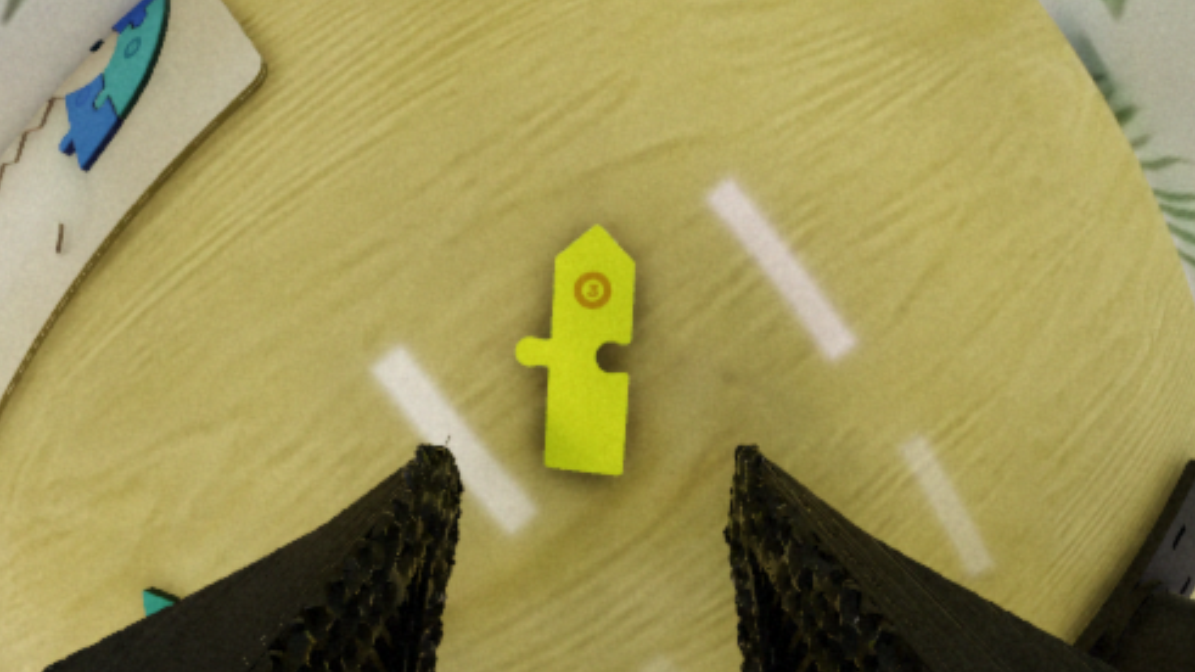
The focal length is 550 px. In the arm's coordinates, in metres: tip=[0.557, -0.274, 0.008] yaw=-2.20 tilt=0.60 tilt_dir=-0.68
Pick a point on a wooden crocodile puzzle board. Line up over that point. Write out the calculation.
Wooden crocodile puzzle board: pixel (195, 84)
Spot straight below the gripper: (585, 446)
Offset right in the image ~ -0.145 m
Offset up in the image ~ 0.119 m
Image right, in the arm's axes = (cos(yaw), sin(yaw)) = (cos(-2.20), sin(-2.20)) = (-0.589, -0.808)
Image up, in the arm's axes = (-sin(yaw), cos(yaw)) = (0.808, -0.589)
Move = offset right * image right + offset up * image up = -0.145 * (-0.589, -0.808) + 0.119 * (0.808, -0.589) = (0.182, 0.047) m
Target = tip + move = (0.557, -0.274) + (0.182, 0.047) = (0.739, -0.227) m
Distance to move = sqrt(0.182**2 + 0.047**2) = 0.188 m
Lined up to begin with (within 0.02 m)? 0.188 >= 0.02, so no
